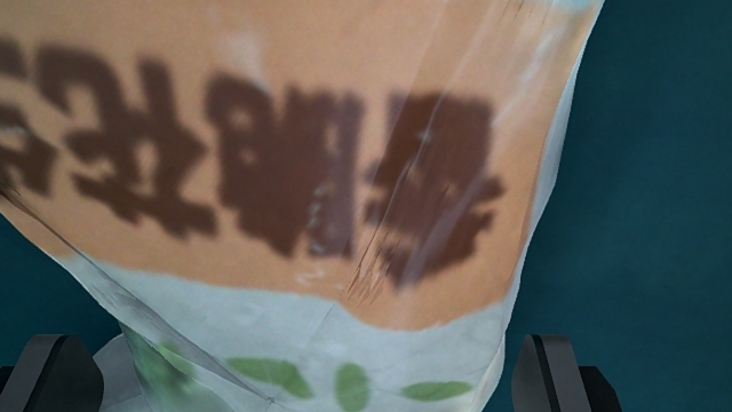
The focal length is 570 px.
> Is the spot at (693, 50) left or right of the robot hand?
right
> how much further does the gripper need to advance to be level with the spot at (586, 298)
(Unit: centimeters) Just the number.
1.3
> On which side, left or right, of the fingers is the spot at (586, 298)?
right
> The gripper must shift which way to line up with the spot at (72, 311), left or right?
left
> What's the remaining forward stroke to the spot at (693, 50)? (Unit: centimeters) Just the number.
1.2
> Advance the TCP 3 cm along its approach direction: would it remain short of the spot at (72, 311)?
No
